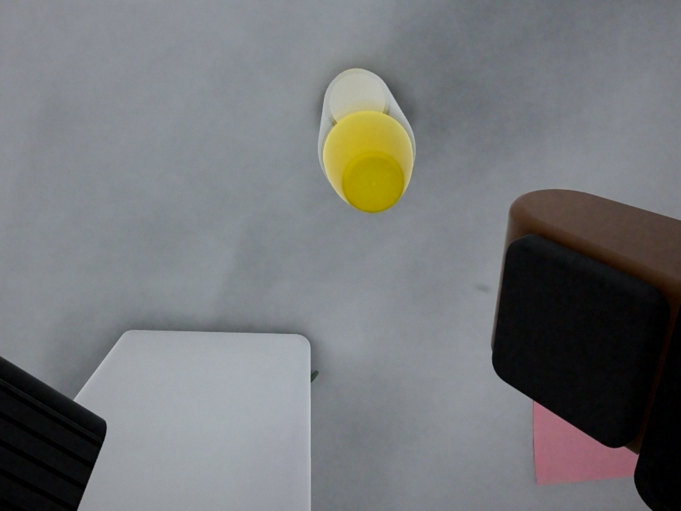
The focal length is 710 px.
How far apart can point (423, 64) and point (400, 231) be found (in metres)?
0.066

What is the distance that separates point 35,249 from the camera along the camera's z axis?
289mm

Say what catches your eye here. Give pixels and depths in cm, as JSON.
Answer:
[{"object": "yellow cap", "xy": [365, 163], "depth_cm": 13.8}]

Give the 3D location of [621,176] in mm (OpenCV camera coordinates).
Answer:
(111, -31, 280)

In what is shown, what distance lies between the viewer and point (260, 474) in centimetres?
20.4

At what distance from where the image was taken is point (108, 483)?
19.8 cm

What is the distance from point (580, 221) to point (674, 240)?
0.011 m

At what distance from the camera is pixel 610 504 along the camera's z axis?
13.10 inches

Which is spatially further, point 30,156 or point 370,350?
point 370,350

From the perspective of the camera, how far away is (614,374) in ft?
0.271

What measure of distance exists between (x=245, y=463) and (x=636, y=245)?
15.3cm

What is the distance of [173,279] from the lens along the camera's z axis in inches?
11.56

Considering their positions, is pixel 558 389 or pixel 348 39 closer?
pixel 558 389

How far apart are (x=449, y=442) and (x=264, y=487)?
0.143m

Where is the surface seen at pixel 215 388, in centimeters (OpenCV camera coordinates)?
(-4.5, 4.7, 25.2)

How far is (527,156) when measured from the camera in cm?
27.7

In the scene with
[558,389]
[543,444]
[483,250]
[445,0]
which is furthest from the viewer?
[543,444]

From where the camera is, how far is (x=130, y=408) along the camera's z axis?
23.7 cm
